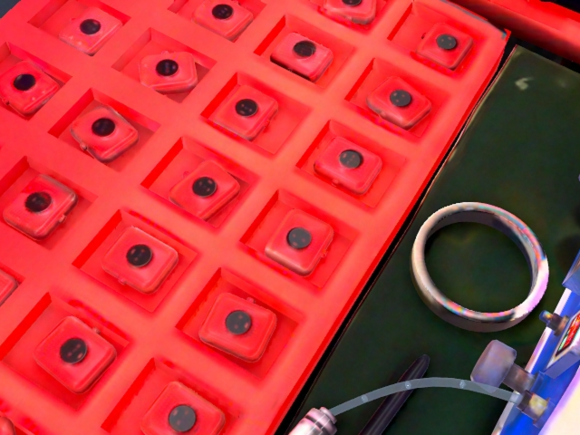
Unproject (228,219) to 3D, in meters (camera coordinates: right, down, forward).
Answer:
(-0.040, 0.001, 0.495)

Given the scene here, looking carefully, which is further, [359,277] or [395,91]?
[395,91]

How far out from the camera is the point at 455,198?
513 millimetres

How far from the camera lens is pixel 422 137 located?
0.539 metres

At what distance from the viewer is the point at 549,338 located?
445 millimetres

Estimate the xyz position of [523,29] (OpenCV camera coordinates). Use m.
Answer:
(0.198, -0.159, 0.652)

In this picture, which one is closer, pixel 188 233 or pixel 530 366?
pixel 530 366

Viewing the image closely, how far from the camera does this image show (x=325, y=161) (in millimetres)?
527

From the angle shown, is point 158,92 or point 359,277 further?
point 158,92

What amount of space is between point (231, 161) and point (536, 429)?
0.264 metres

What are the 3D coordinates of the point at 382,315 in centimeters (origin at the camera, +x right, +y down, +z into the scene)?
(5.7, 6.0, 46.7)

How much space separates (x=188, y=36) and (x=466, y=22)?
216mm

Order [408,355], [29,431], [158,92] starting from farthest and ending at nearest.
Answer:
[158,92] > [408,355] > [29,431]

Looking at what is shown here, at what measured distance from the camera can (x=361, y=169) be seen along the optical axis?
0.525 m

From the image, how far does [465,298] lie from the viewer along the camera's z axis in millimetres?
477

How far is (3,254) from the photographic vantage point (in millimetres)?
473

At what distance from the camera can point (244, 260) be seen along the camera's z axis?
0.481 meters

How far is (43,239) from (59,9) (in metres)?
0.204

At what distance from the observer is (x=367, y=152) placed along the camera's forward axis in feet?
1.749

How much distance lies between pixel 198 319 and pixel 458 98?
9.81 inches

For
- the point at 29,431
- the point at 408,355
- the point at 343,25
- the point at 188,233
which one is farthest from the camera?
the point at 343,25

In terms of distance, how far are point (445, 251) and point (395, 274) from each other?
3.8 centimetres

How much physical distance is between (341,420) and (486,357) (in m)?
0.091
